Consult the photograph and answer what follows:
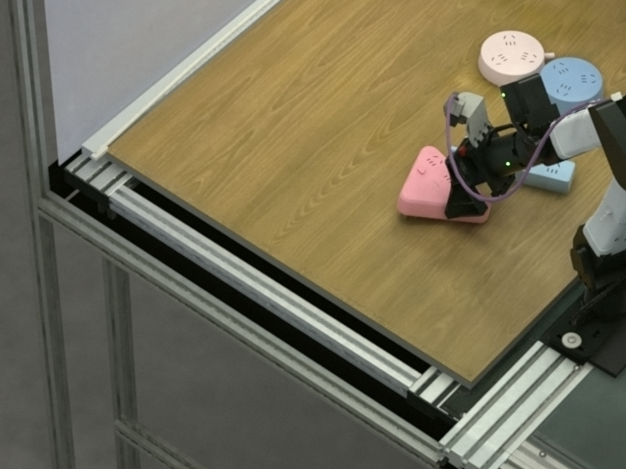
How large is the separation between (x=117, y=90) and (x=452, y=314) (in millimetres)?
638

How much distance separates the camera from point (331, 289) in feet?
12.105

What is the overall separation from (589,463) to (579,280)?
1.133 feet

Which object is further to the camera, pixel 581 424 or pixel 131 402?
pixel 131 402

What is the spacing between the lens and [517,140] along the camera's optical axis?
3.646m

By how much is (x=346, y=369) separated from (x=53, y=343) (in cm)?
61.8

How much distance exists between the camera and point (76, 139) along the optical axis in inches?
151.88

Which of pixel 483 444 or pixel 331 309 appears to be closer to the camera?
pixel 483 444

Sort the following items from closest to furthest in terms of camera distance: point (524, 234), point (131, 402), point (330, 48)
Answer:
1. point (524, 234)
2. point (330, 48)
3. point (131, 402)

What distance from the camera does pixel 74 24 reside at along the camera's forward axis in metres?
3.691

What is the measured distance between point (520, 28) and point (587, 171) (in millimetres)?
318

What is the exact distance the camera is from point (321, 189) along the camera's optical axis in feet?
12.523

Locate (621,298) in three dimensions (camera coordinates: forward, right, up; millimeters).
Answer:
(3601, 435, -90)

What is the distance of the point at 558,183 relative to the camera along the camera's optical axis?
12.477 feet

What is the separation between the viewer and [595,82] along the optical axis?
3.925 meters

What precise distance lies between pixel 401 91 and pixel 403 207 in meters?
0.277

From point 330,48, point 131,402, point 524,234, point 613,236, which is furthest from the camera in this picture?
point 131,402

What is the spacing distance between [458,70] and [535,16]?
0.178 m

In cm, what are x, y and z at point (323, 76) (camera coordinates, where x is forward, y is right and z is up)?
(397.3, 1.7, 24.5)

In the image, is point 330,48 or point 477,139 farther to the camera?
point 330,48

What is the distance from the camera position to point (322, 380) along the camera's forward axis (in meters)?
3.643

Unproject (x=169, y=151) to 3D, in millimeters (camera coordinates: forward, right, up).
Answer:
(3864, -217, 126)

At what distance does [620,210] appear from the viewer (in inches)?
135.24
